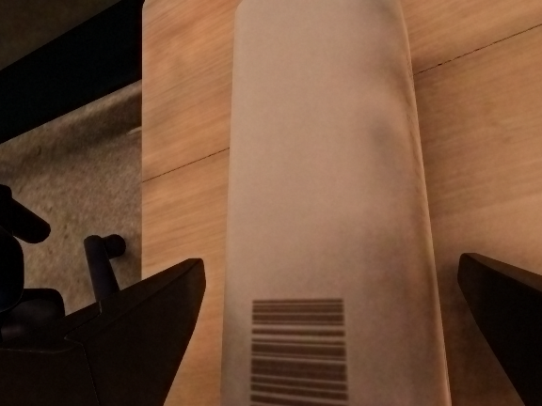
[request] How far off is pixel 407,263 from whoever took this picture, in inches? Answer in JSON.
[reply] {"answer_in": 3.0}
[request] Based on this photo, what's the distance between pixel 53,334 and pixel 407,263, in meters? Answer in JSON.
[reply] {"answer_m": 0.071}
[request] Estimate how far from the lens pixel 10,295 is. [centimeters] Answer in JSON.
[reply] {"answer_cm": 24.3}
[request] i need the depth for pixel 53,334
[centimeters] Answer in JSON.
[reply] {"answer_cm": 6.4}
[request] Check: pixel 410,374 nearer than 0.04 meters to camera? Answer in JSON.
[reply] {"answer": false}
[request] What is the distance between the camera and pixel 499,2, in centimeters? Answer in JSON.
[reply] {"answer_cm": 12.6}
